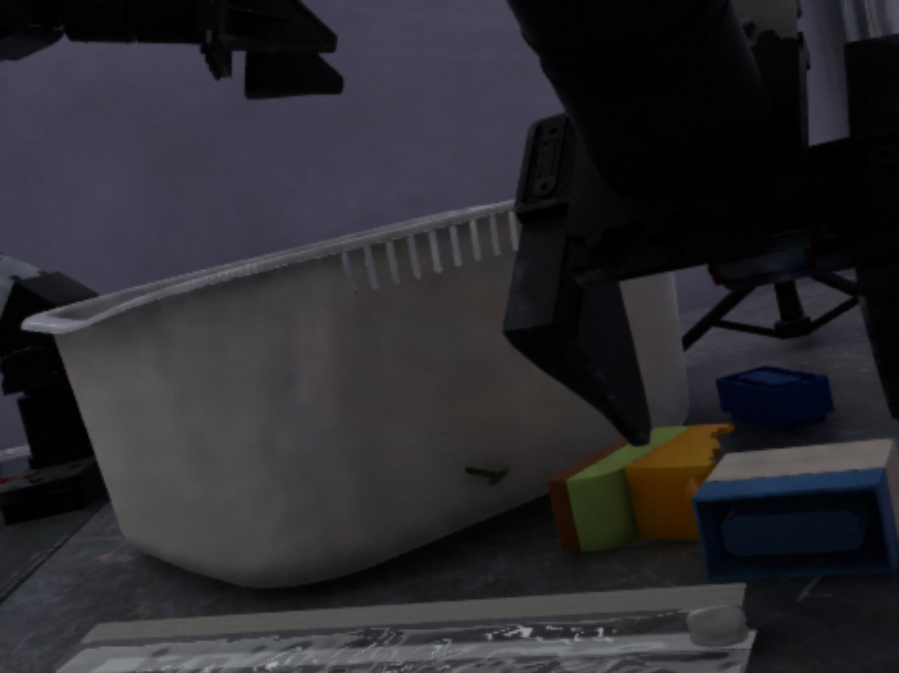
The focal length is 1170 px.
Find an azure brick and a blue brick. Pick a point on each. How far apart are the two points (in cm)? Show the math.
Azure brick: at (743, 534), depth ≈ 42.0 cm
Blue brick: at (786, 408), depth ≈ 60.5 cm
Gap across the image ≈ 9.4 cm
Depth gap = 60.5 - 42.0 = 18.5 cm
Distance = √(gap across the image² + depth gap²) = √(9.4² + 18.5²) = 20.8 cm
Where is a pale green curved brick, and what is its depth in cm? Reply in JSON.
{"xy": [594, 500], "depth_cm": 48.9}
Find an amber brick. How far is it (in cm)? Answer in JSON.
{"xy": [662, 517], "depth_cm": 48.4}
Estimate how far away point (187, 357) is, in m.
0.513
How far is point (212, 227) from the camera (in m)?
1.238
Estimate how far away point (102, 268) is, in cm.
125.6
